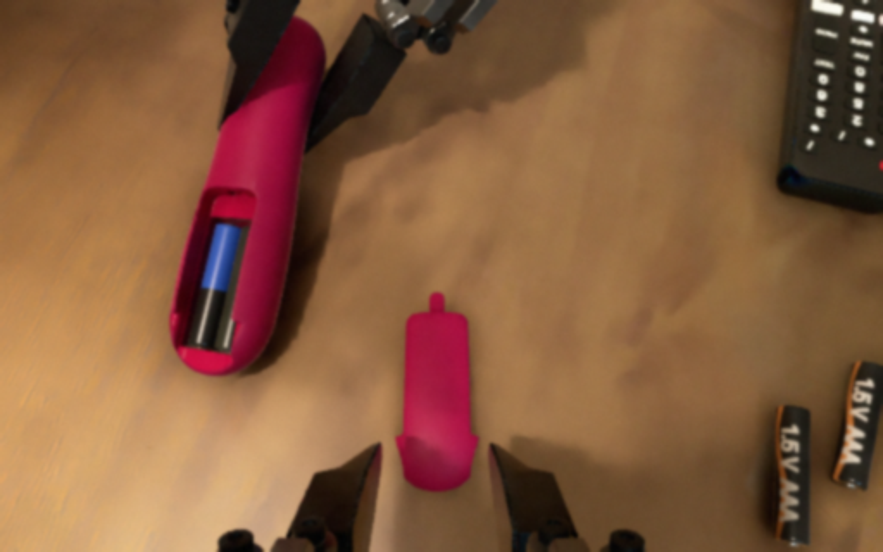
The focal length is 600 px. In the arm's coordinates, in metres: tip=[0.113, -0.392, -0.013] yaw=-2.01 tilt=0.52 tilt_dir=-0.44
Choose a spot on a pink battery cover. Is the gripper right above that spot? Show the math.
Pink battery cover: pixel (438, 421)
Spot straight below the gripper: (435, 458)
Error right in the image: about 0.001 m
Error up in the image: about 0.012 m
Image right, in the arm's axes = (cos(yaw), sin(yaw)) = (cos(-2.01), sin(-2.01)) = (-0.425, -0.905)
Image up, in the arm's axes = (-sin(yaw), cos(yaw)) = (0.905, -0.425)
Move = error right * image right + error up * image up = 0.001 * (-0.425, -0.905) + 0.012 * (0.905, -0.425) = (0.010, -0.006) m
Target = tip + move = (0.113, -0.392) + (0.010, -0.006) = (0.123, -0.398) m
Distance to move = sqrt(0.010^2 + (-0.006)^2) = 0.012 m
Lined up (within 0.02 m)? 0.012 < 0.02, so yes
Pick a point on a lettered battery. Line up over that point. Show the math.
Lettered battery: pixel (795, 425)
Spot straight below the gripper: (435, 458)
Error right in the image: about 0.120 m
Error up in the image: about 0.011 m
Image right, in the arm's axes = (cos(yaw), sin(yaw)) = (cos(-2.01), sin(-2.01)) = (-0.425, -0.905)
Image up, in the arm's axes = (-sin(yaw), cos(yaw)) = (0.905, -0.425)
Move = error right * image right + error up * image up = 0.120 * (-0.425, -0.905) + 0.011 * (0.905, -0.425) = (-0.041, -0.113) m
Target = tip + move = (0.113, -0.392) + (-0.041, -0.113) = (0.072, -0.505) m
Distance to move = sqrt((-0.041)^2 + (-0.113)^2) = 0.120 m
Lined up to begin with (within 0.02 m)? 0.120 >= 0.02, so no
